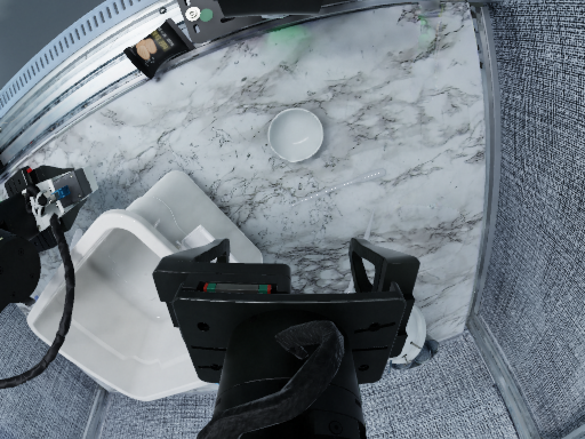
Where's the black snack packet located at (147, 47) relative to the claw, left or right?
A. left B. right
A
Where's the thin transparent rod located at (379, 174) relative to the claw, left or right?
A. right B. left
A
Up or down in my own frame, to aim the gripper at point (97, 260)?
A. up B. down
B
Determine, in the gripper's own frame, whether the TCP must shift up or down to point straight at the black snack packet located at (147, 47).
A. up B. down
A
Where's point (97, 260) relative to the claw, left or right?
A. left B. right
A
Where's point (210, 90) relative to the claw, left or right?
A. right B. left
B
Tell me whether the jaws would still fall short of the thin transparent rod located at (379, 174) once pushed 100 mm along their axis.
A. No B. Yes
B
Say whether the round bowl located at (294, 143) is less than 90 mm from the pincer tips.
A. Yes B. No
B
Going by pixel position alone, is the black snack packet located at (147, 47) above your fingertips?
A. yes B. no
A
